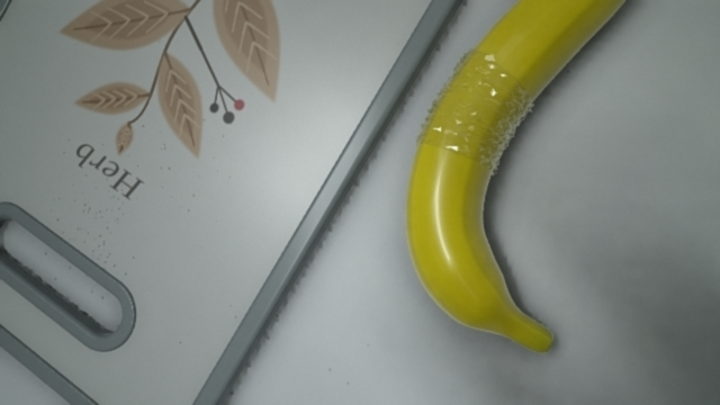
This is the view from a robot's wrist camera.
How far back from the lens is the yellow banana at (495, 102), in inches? roughly 10.0 in
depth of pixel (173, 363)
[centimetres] roughly 31.4 cm
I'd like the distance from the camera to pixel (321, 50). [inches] roughly 12.0 in
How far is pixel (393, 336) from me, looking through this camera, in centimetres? roughly 29.9 cm
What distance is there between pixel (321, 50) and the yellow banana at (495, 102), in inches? roughly 3.7 in
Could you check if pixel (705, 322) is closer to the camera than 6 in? no
